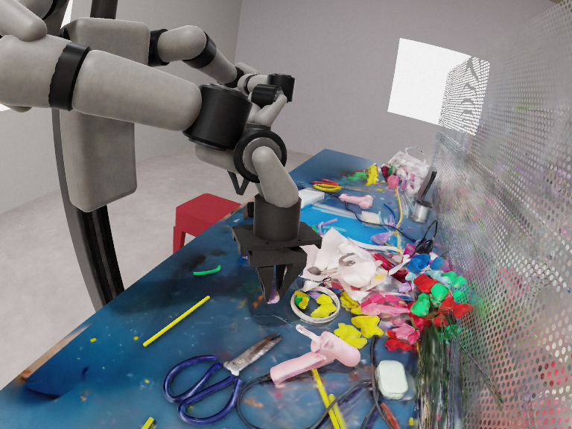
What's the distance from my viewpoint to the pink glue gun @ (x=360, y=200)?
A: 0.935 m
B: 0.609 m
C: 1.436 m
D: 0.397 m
A

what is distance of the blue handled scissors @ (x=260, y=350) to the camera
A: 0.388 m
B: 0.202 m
A

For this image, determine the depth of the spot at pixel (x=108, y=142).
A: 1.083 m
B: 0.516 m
B

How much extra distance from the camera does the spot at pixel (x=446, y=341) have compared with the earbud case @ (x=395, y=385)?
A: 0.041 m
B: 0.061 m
B

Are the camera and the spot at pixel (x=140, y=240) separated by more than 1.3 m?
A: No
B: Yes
B

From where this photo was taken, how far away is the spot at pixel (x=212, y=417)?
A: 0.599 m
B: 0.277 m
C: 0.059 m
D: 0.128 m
B

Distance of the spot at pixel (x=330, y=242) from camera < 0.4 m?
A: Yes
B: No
B

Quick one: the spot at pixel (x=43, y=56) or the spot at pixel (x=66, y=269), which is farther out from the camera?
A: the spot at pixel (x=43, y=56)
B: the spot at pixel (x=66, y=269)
B

